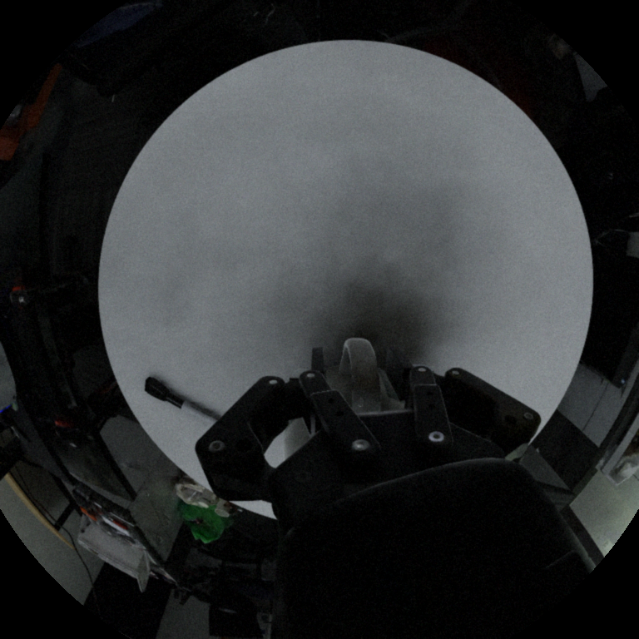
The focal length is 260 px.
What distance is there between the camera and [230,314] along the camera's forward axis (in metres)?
0.20

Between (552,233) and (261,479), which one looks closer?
(261,479)

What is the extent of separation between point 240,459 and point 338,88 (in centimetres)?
24.8

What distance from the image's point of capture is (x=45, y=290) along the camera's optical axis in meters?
0.18

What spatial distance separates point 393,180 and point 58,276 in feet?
1.42

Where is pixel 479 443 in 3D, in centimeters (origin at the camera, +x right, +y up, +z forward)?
(5.8, -4.5, 7.3)

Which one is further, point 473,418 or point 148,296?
point 148,296

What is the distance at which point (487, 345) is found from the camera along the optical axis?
213mm

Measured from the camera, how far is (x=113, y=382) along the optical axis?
14.19 inches

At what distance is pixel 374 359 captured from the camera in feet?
0.50

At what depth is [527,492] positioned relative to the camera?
0.096 feet

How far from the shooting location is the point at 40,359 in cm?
20.3

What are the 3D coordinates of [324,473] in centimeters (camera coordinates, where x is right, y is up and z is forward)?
(0.2, -4.7, 6.9)

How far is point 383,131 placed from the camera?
0.524 ft

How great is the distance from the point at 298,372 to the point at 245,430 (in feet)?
0.19

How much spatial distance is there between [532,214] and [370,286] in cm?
18.5

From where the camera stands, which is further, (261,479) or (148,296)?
(148,296)
